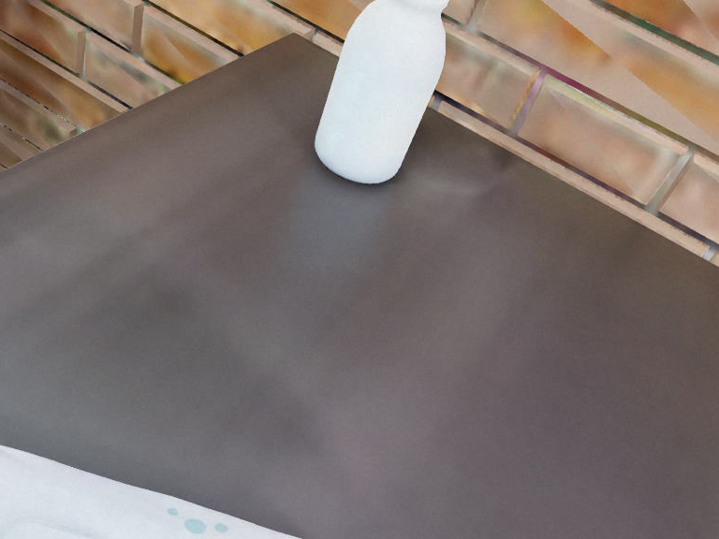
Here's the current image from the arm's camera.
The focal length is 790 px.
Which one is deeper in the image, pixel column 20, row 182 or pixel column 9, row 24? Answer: pixel column 9, row 24
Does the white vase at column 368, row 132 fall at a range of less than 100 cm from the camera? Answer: yes
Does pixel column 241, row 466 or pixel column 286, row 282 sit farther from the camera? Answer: pixel column 286, row 282
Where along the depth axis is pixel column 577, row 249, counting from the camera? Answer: 55.9 cm
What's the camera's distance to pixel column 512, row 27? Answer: 60.2 cm
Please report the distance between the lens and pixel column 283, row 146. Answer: 54.1 cm
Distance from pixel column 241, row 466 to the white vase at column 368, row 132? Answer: 24.2 cm
